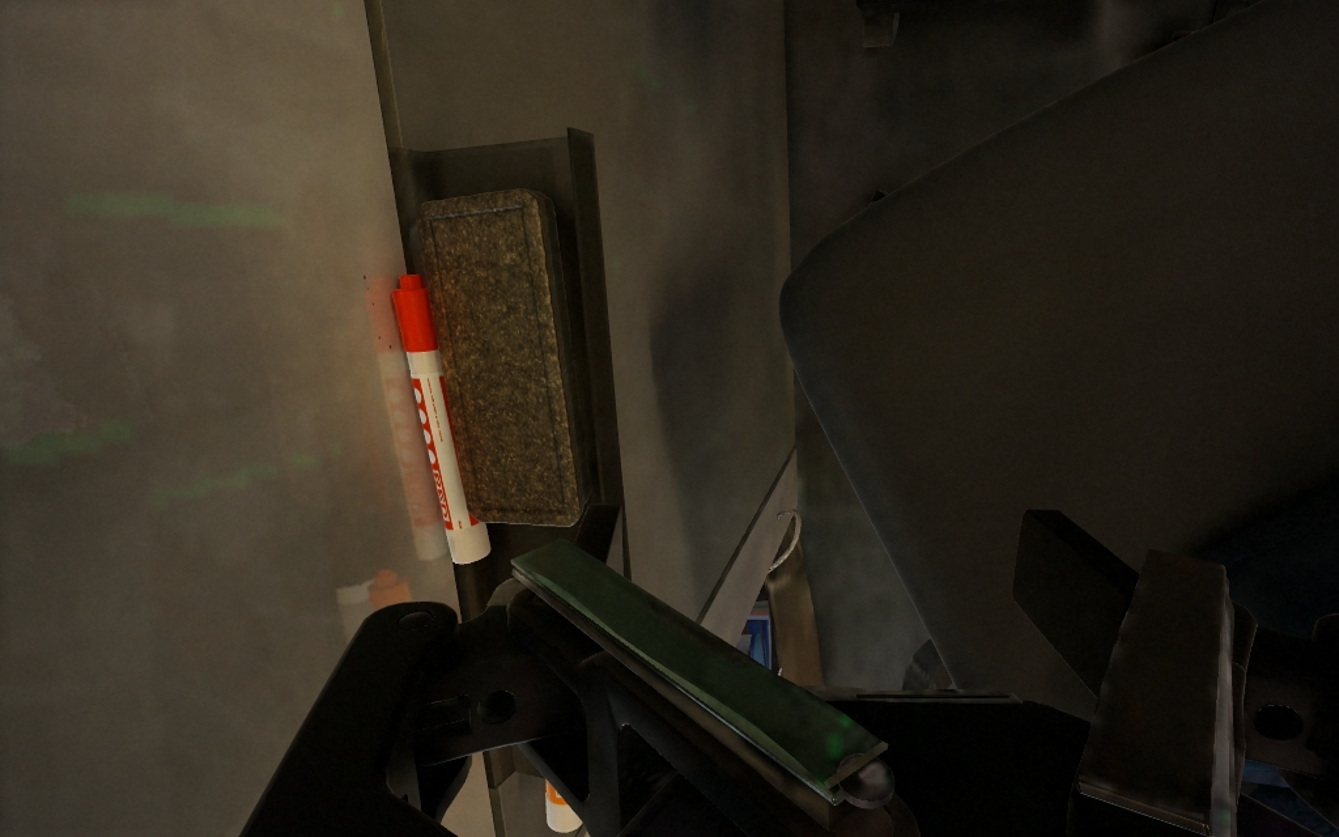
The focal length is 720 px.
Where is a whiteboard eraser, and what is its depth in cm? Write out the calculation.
Location: (518, 306)
Opposite edges: (482, 193), (526, 524)
Apparent size = √((526 − 482)² + (524 − 193)²) = 334 px
Real size ≈ 12.5 cm
Distance from the camera = focal length × real size / apparent size = 720 × 12.5 / 334 = 26.9 cm
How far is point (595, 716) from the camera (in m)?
0.091
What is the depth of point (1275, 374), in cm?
33.9
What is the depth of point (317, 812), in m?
0.071
